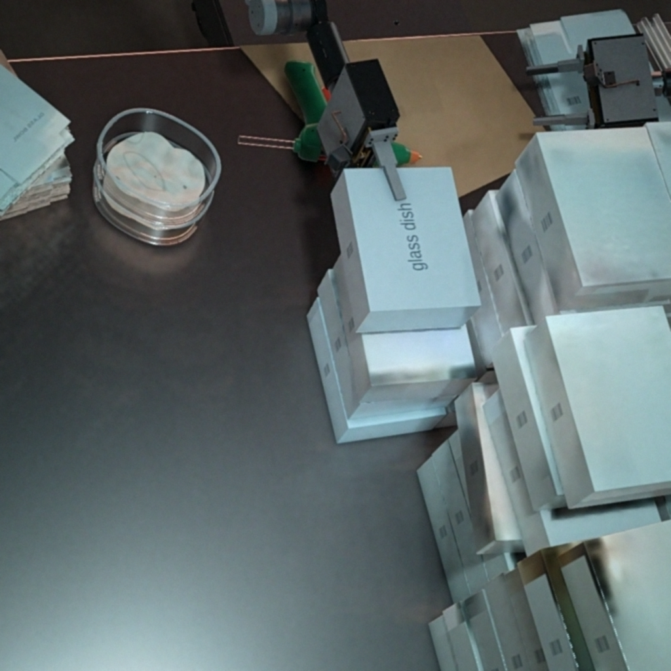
Where along the depth axis is the box seen at column 402, row 278, counting from the camera in m?
=> I'd estimate 1.5 metres.
What's the camera's distance to pixel column 651, row 218 in m?
=> 1.4 metres from the camera.
I'm wondering how far the box seen at column 402, row 278 is from the clear round container seen at column 163, row 173. Give it in m.
=> They're about 0.4 metres apart.
Can you tell how far the clear round container seen at column 163, row 173 is from the camera in m?
=> Around 1.7 metres.
Pixel column 25, row 339 or pixel column 614, row 639: which one is farther away from the camera?
=> Pixel column 25, row 339 is further away.
Give me the range from the camera to pixel column 155, row 436. Give it in m.
=> The camera is 1.6 metres from pixel column 155, row 436.
